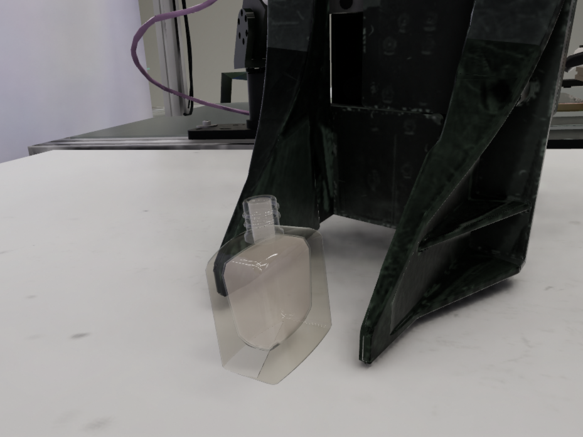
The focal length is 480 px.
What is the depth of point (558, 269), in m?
0.181
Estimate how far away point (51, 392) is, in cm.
13.0
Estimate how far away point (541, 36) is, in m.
0.132
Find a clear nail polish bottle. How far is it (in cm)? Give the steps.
Location: (284, 293)
Edge pixels: (257, 195), (277, 383)
Span in pixels = √((277 - 257)² + (383 - 195)²) = 189 px
Physical span ≈ 5.0 cm
Distance = focal length · physical span / span in pixels = 480 · 5.0 / 189 = 12.7 cm
